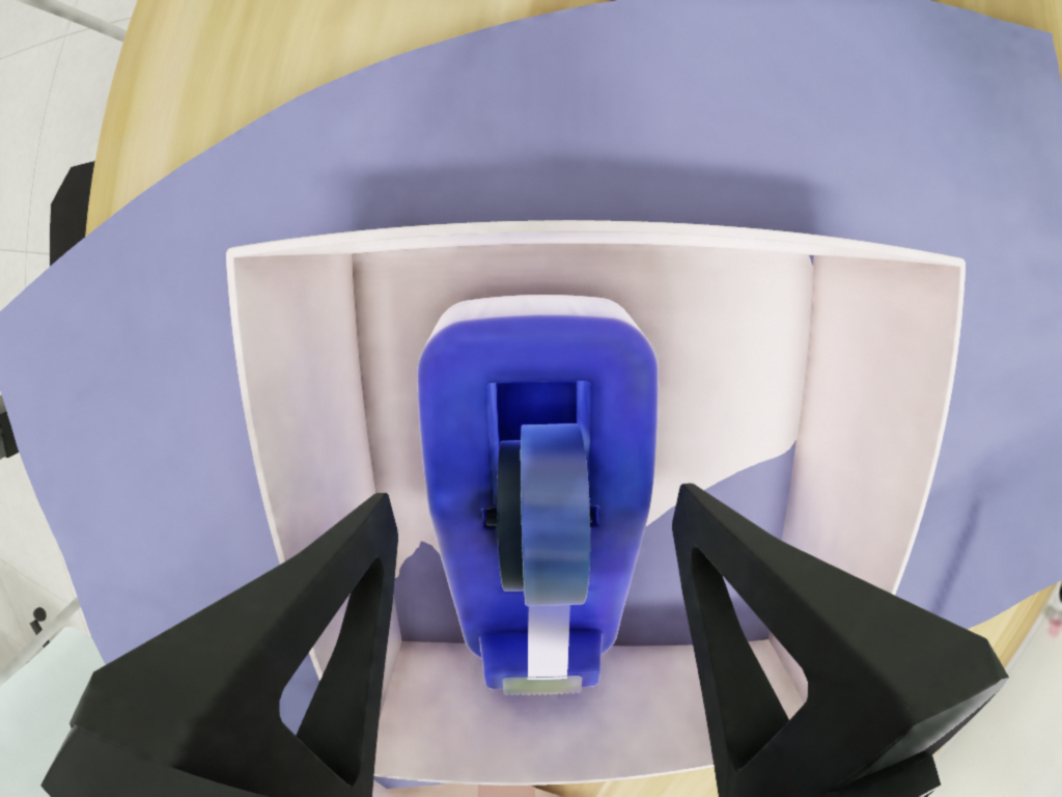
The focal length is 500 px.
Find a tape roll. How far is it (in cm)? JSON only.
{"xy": [535, 488], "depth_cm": 9.3}
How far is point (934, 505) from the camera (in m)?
0.16
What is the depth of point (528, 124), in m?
0.13
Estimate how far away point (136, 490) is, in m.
0.16
